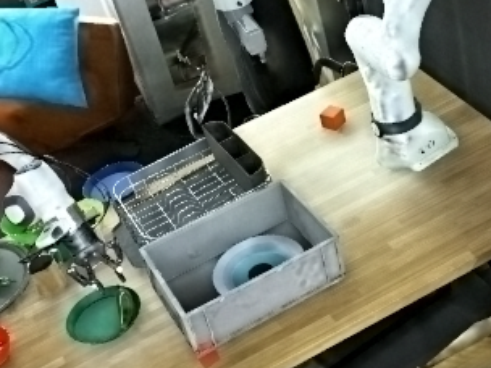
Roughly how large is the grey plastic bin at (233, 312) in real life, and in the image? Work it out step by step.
Real size ≈ 43.4 cm
Opposite edges: (163, 304), (327, 222)
Size in the image = √((327 - 163)² + (304 - 222)²) = 183 px
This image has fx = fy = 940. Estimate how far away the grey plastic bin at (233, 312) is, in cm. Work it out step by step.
Distance = focal length × real size / size in the image = 940 × 43.4 / 183 = 222.9 cm
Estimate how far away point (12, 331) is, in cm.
227.6
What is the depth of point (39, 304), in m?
2.337
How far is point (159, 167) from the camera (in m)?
2.538
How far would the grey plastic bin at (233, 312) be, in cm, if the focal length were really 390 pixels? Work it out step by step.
Distance = focal length × real size / size in the image = 390 × 43.4 / 183 = 92.5 cm
